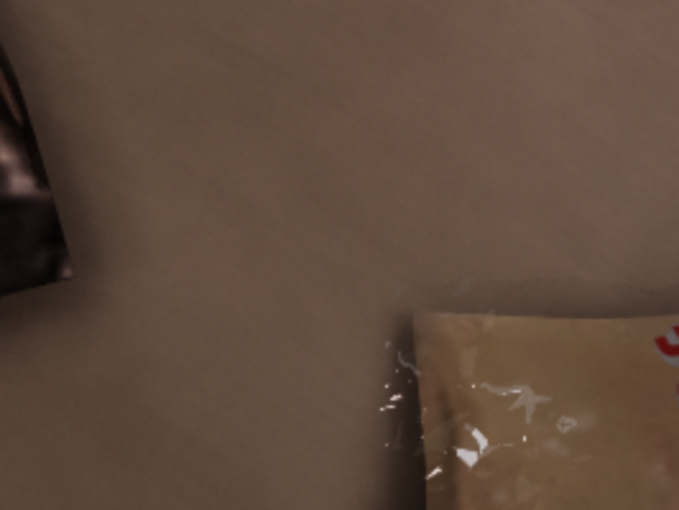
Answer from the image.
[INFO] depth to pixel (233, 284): 11.8 centimeters
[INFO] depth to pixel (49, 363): 11.2 centimeters
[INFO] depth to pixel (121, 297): 11.6 centimeters
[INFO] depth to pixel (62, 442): 10.7 centimeters
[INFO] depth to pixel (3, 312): 11.4 centimeters
